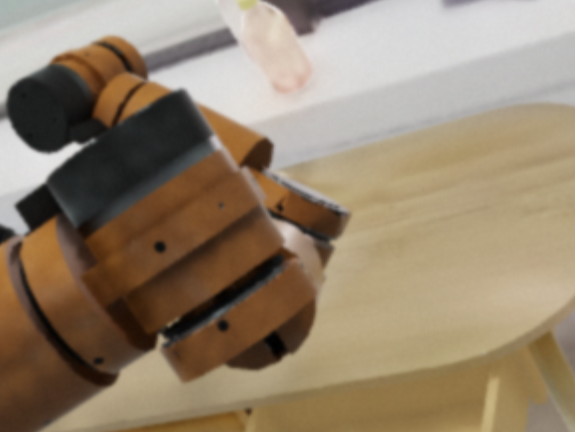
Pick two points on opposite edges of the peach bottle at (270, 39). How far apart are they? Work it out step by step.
Physical size ~ 8.5 cm
Endpoints: (250, 53), (291, 27)
Apparent size = sqrt((291 - 250)**2 + (53 - 27)**2) = 49 px
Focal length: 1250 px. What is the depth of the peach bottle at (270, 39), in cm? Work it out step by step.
Distance = focal length * physical size / apparent size = 1250 * 8.5 / 49 = 216.8 cm
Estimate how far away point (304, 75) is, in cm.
226.5
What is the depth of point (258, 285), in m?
0.864
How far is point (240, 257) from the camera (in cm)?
85.9
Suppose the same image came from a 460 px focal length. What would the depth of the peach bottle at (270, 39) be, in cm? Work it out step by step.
Distance = focal length * physical size / apparent size = 460 * 8.5 / 49 = 79.8 cm
